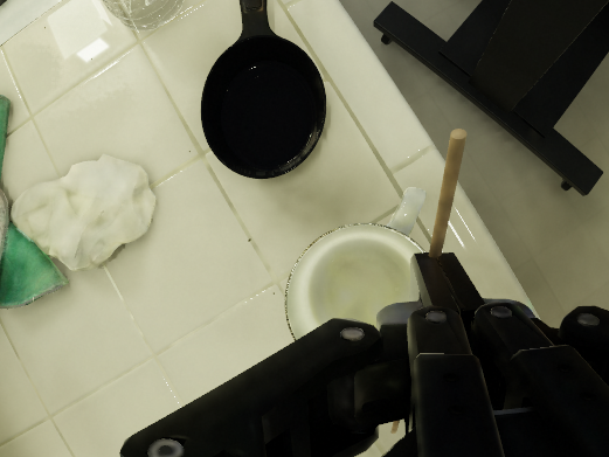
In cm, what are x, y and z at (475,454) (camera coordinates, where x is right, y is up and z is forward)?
(2.3, -3.1, 7.6)

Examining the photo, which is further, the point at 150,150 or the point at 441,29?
the point at 441,29

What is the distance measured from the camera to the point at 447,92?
1348 mm

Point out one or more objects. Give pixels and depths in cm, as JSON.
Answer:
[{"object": "green grey cloth", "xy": [12, 271], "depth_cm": 44.6}, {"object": "crumpled white cloth", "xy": [74, 212], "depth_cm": 44.2}, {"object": "black pan", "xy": [256, 118], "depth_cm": 42.9}, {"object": "wooden stick", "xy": [449, 174], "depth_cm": 13.6}]

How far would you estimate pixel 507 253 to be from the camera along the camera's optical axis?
1316 millimetres

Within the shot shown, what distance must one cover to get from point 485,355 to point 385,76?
347 mm

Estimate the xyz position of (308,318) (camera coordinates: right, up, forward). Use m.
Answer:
(0.002, -0.057, 0.378)

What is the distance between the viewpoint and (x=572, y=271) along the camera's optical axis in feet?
4.26

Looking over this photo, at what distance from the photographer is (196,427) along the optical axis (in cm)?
9.0

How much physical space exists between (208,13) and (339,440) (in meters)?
0.41

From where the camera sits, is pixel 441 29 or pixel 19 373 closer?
pixel 19 373

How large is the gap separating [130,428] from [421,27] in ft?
3.60

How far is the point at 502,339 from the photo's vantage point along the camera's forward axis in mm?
112

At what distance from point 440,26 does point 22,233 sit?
116.7 centimetres

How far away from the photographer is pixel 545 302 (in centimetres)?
130.2

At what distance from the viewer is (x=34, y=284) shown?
0.44 m

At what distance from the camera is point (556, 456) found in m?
0.08
